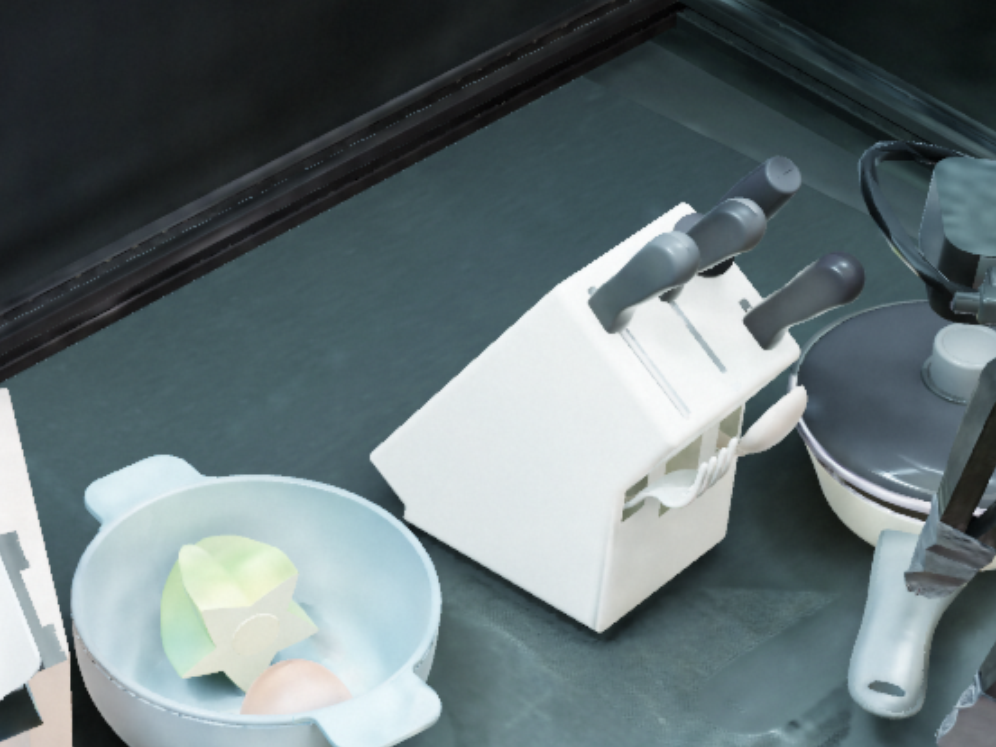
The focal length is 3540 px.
Measured across, the green vegetable comes to 53 mm.
The distance of the toy kitchen knife located at x=746, y=221 from the green vegetable located at x=253, y=619 is about 208 mm.
The toy knife located at x=623, y=296 lies at roughly 1139 mm from the camera.
Measured from the camera, the toy kitchen knife located at x=746, y=221 is 1134 mm away.
